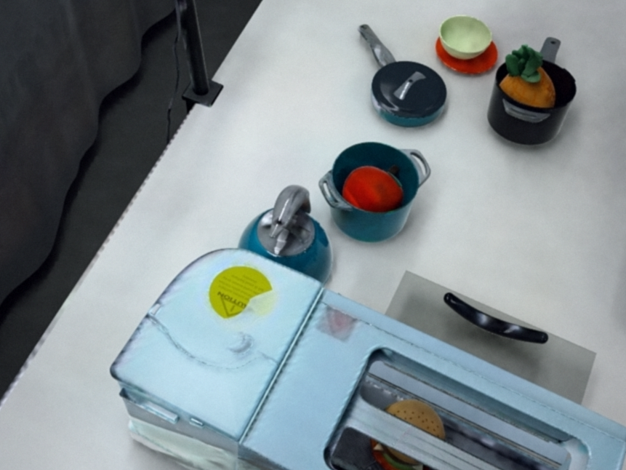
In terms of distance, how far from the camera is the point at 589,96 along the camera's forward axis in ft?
3.964

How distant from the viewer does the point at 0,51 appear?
1.436m

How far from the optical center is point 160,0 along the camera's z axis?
2.149 m

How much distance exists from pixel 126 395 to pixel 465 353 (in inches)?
12.75

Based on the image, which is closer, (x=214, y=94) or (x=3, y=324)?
(x=214, y=94)

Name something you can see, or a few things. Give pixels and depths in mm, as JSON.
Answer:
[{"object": "pale green bowl", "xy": [472, 41], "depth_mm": 1236}, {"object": "teal pot", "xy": [358, 157], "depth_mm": 1050}, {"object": "light blue toaster oven", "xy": [273, 369], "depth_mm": 721}, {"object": "small frying pan", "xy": [378, 108], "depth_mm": 1146}, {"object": "black saucepan", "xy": [518, 131], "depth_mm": 1103}, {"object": "teal kettle", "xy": [290, 198], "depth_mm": 919}]

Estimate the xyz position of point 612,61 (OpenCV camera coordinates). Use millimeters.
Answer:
(483, -280, 1251)

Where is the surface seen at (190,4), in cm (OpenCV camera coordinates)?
(-16.3, -30.4, 101.6)

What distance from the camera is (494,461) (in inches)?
33.69

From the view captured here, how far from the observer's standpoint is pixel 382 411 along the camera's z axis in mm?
734

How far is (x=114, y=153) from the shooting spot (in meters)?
2.039

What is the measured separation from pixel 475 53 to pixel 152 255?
0.579 metres

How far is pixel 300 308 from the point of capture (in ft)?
2.483

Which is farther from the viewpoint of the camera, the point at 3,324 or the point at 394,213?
the point at 3,324

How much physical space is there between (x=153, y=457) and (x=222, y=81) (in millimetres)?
573

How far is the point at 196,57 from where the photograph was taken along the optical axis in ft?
3.584

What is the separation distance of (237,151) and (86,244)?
910 millimetres

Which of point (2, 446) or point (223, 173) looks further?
point (223, 173)
